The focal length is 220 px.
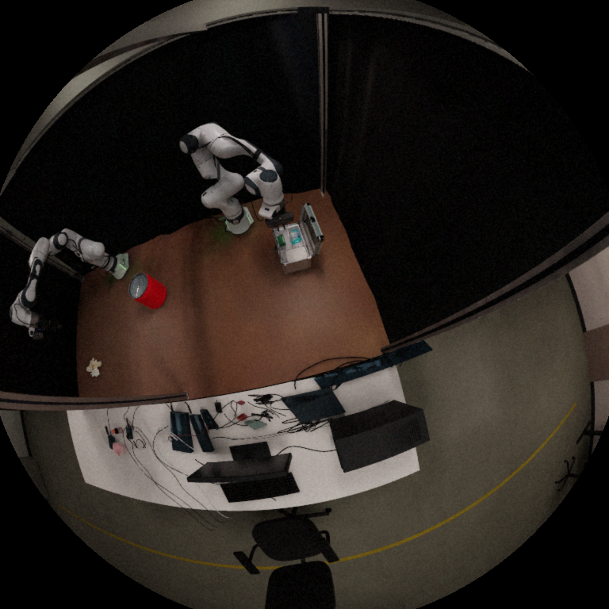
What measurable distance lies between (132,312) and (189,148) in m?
1.145

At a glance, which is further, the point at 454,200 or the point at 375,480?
the point at 375,480

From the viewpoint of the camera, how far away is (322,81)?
651 millimetres

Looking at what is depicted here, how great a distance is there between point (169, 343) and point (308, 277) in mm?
928

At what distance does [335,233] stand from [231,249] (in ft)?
2.162

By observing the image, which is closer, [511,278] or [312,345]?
[511,278]

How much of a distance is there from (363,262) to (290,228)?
17.90 inches

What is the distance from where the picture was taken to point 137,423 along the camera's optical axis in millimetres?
1026

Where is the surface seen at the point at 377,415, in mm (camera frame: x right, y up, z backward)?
(321, -489, -870)

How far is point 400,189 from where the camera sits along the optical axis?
0.635 metres

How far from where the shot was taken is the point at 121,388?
3.575 feet

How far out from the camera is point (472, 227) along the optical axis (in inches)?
15.13

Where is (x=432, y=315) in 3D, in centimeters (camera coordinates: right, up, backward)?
(41.3, -3.7, -63.9)

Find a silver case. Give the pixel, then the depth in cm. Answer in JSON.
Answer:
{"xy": [308, 230], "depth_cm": 120.0}

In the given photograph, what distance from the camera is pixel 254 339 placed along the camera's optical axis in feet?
3.809

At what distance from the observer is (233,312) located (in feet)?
3.972

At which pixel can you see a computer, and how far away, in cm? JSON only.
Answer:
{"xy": [381, 435], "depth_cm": 69.8}

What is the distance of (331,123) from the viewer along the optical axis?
0.956 meters

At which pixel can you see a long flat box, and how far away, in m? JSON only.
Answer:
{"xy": [361, 371], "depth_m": 1.072}

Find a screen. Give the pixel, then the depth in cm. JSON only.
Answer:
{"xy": [255, 467], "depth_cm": 77.8}

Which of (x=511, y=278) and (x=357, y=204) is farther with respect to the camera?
(x=357, y=204)
